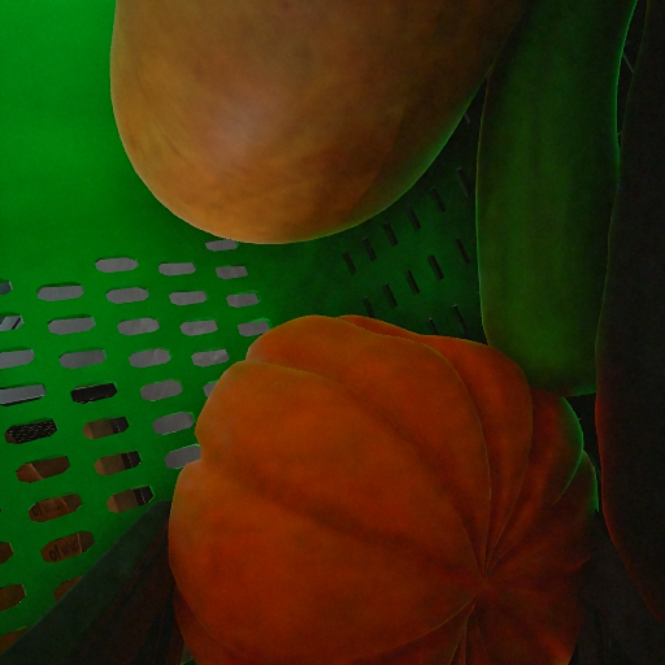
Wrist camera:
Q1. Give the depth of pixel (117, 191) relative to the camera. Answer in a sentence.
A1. Pixel (117, 191) appears at a camera distance of 13.2 centimeters.

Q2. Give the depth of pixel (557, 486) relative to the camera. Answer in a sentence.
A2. Pixel (557, 486) appears at a camera distance of 8.6 centimeters.

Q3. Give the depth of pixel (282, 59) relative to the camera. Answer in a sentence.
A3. Pixel (282, 59) appears at a camera distance of 7.6 centimeters.

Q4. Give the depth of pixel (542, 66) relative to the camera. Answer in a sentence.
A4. Pixel (542, 66) appears at a camera distance of 8.4 centimeters.

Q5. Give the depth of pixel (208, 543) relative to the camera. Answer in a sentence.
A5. Pixel (208, 543) appears at a camera distance of 7.3 centimeters.

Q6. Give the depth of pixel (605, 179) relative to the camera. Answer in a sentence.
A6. Pixel (605, 179) appears at a camera distance of 8.4 centimeters.

